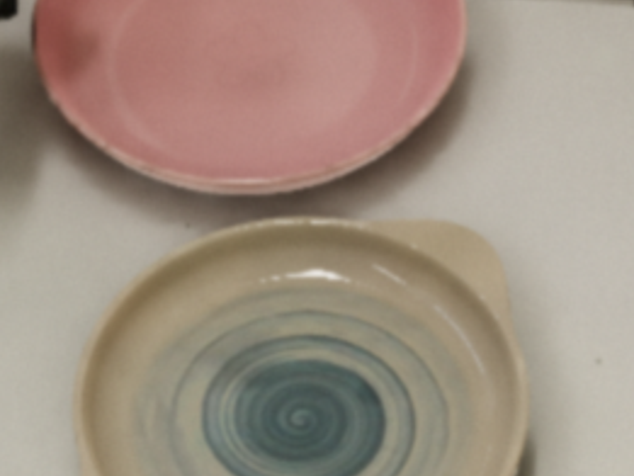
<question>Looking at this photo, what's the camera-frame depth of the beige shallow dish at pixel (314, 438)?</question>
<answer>~1159 millimeters</answer>
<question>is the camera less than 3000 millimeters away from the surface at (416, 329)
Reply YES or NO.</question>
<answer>YES</answer>
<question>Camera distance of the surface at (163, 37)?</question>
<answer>~1313 millimeters</answer>
